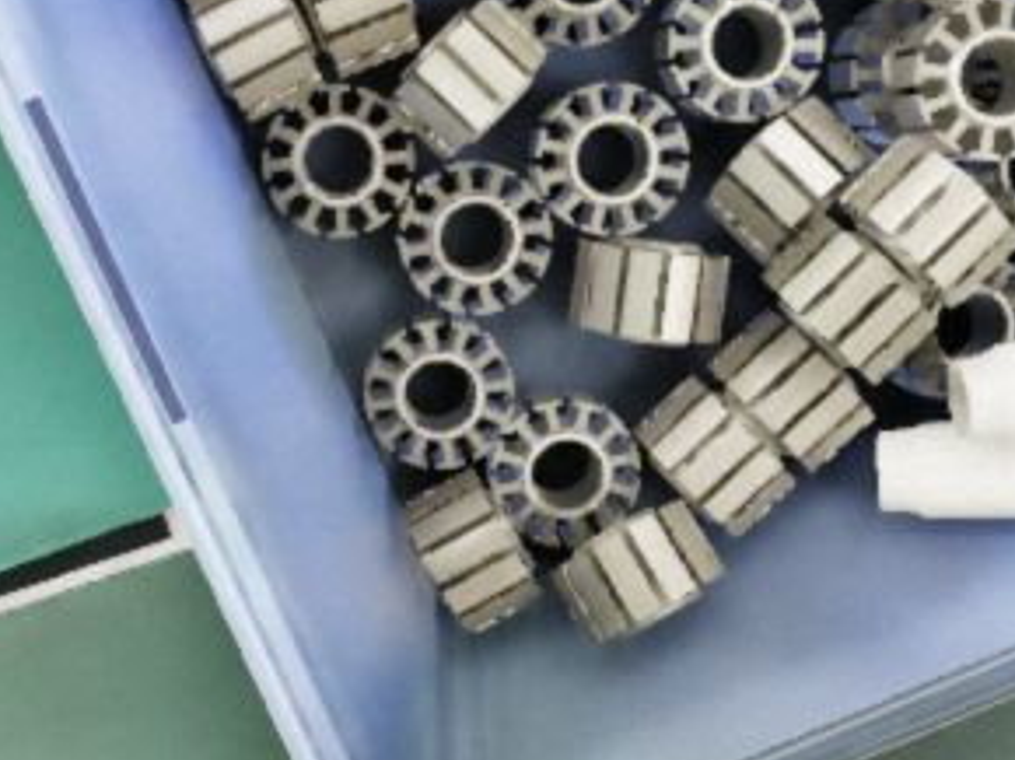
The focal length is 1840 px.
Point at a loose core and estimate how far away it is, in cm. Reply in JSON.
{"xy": [911, 194], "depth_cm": 19.6}
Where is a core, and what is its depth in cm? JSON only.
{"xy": [456, 78], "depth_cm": 20.3}
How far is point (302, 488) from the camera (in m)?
0.191
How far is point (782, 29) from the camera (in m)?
0.208
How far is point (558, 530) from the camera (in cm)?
22.8
